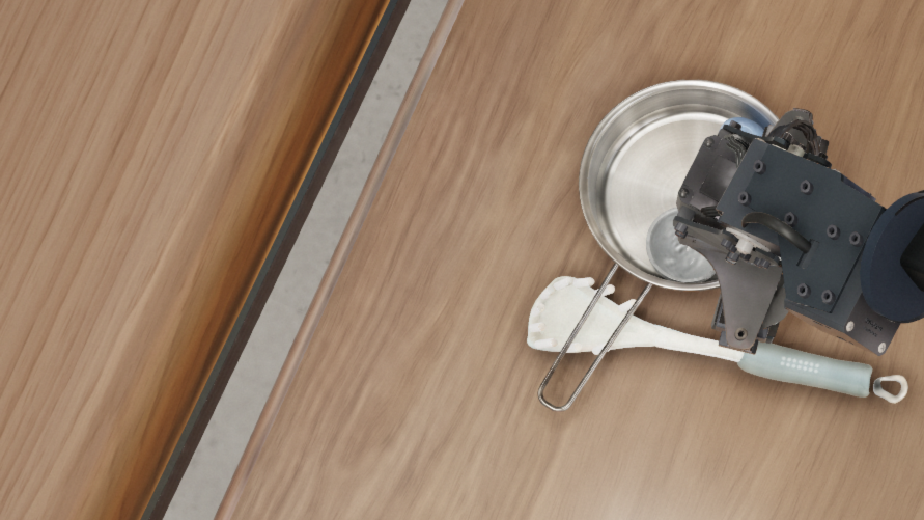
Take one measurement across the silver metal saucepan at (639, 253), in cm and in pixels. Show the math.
True size ≈ 13.4 cm
Opposite edges: (602, 359), (700, 80)
Size in pixels = √((700 − 602)² + (359 − 80)²) = 296 px
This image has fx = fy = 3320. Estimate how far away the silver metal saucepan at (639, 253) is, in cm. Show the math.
Distance = focal length × true size / size in pixels = 3320 × 13.4 / 296 = 150.3 cm
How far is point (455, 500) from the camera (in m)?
1.46
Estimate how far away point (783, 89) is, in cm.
149.9
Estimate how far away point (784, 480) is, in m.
1.46
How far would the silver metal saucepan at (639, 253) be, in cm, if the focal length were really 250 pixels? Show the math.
Distance = focal length × true size / size in pixels = 250 × 13.4 / 296 = 11.3 cm
